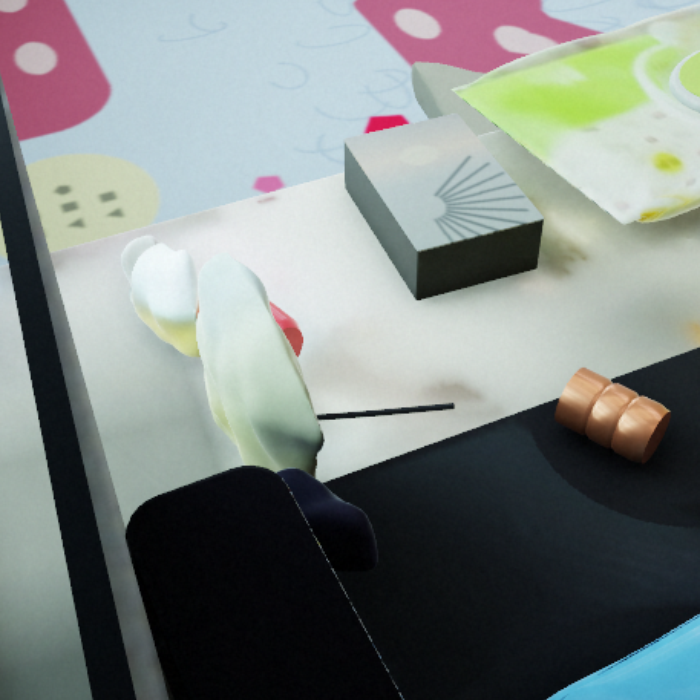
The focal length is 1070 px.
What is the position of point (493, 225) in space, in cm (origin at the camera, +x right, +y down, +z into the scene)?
(5.8, -5.0, 43.4)

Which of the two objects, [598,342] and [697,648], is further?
[598,342]

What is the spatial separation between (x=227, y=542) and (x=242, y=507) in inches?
0.47

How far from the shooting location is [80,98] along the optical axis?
1.544 metres

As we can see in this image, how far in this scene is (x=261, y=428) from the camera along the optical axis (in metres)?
0.329

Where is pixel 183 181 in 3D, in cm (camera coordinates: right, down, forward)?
(-21.8, -22.0, 139.5)

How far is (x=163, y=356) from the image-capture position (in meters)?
0.422

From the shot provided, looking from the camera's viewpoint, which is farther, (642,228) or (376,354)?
(642,228)

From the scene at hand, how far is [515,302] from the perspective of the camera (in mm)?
441

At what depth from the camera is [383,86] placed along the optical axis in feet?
5.095

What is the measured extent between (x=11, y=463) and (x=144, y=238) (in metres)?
0.104

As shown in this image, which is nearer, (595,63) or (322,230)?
(322,230)

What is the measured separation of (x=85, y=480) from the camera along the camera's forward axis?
122 mm

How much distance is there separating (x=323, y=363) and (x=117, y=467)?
8.9cm

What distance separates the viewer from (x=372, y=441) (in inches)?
15.29

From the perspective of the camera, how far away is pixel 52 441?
126 millimetres

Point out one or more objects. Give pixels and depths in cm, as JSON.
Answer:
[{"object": "small grey black box", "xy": [429, 183], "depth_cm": 45.5}, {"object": "copper cylinder", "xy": [587, 400], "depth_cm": 37.0}, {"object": "pale elongated lobe", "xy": [262, 383], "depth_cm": 32.0}]

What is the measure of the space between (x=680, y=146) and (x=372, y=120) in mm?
1054
